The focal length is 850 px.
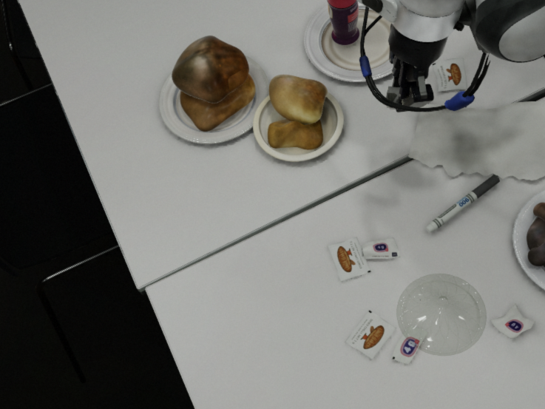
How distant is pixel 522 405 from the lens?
3.697 feet

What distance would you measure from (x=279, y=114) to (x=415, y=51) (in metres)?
0.331

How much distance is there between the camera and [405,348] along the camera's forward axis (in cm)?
117.9

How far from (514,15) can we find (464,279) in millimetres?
447

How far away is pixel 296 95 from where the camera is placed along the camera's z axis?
1.324 m

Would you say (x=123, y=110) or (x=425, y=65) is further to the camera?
(x=123, y=110)

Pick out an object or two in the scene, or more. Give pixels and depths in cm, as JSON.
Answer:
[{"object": "white napkin", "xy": [488, 143], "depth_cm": 132.0}, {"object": "small golden bread", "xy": [289, 100], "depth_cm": 133.0}, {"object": "clear round glassware", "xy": [428, 325], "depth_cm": 116.9}, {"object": "large brown bread", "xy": [219, 63], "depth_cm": 135.4}]

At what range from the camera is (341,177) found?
132.9 cm

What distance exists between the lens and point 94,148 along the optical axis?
1.418m

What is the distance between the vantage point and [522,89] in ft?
4.467

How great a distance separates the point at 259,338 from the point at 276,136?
328 mm

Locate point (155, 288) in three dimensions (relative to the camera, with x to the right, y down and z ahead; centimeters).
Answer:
(-17.7, 12.8, 128.0)

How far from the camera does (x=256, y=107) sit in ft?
4.616

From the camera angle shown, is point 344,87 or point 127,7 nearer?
point 344,87

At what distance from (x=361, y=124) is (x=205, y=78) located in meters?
0.263

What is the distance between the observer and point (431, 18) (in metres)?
1.012

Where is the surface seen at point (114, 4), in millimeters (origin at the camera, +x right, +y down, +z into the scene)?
(-291, -369, 1566)

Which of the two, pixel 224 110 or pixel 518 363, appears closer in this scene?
pixel 518 363
